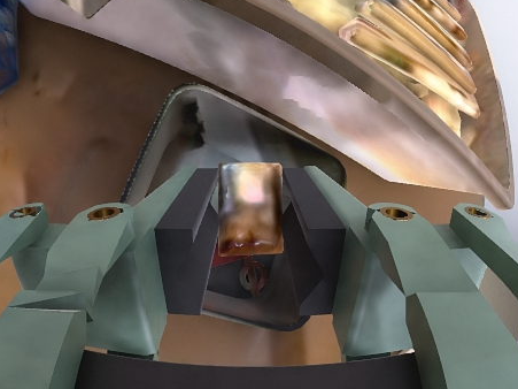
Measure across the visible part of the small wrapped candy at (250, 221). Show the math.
True span ≈ 3.2 cm
Edges: (250, 163), (250, 255)
Span in pixels = 255 - 163 = 92 px
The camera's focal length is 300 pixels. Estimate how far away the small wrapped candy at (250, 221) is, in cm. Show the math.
Distance from the camera = focal length · true span / span in pixels = 300 · 3.2 / 92 = 10.4 cm
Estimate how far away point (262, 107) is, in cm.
16.8
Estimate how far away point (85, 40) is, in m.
0.140
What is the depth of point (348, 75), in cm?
9.0
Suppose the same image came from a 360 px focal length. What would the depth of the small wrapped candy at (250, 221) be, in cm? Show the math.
Distance from the camera = focal length · true span / span in pixels = 360 · 3.2 / 92 = 12.5 cm
